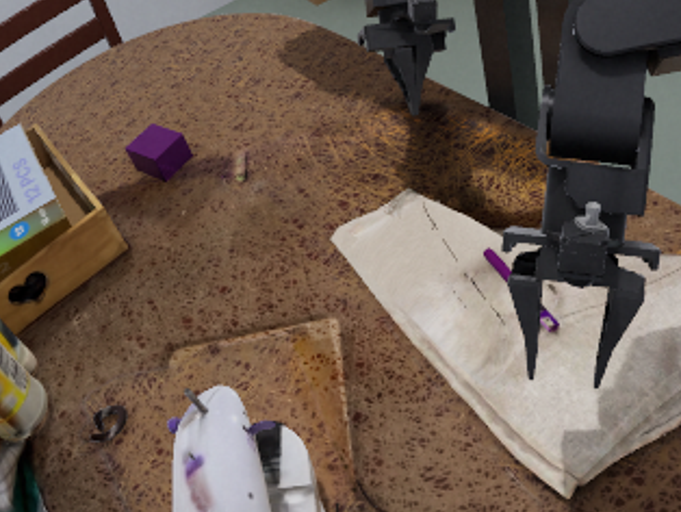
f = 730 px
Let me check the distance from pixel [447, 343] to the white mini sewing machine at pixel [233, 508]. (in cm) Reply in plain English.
Close to 32.8 cm.
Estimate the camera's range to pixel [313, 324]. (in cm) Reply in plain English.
Somewhere near 83.3 cm.
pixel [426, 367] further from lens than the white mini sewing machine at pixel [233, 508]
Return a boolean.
true
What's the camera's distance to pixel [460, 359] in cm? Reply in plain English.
74.4 cm.
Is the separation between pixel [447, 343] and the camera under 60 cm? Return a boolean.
false
